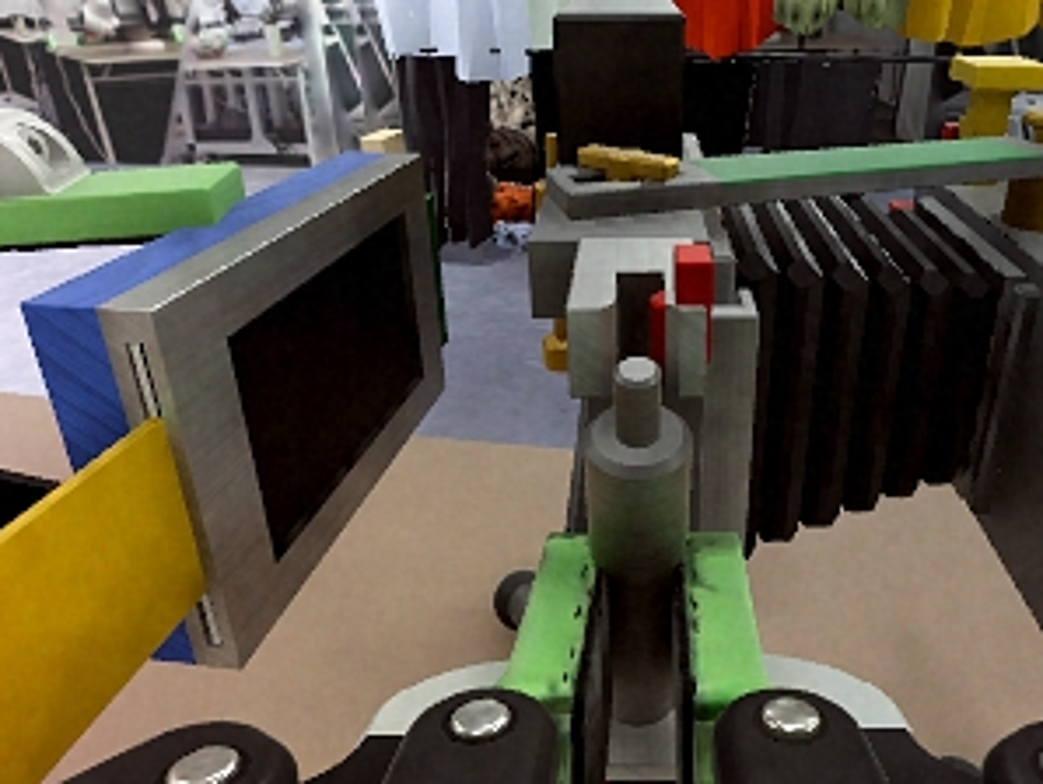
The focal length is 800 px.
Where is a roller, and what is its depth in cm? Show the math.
Pixel: (649, 470)
Endpoints: (588, 542), (686, 542)
Span in pixels = 686 - 588 = 98 px
Actual span ≈ 1.1 cm
Distance = focal length * actual span / span in pixels = 800 * 1.1 / 98 = 9.0 cm
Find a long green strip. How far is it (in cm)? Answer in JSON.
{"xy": [1020, 155], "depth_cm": 13.5}
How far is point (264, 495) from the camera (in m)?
0.134
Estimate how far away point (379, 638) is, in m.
0.287
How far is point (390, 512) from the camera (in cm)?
35.1
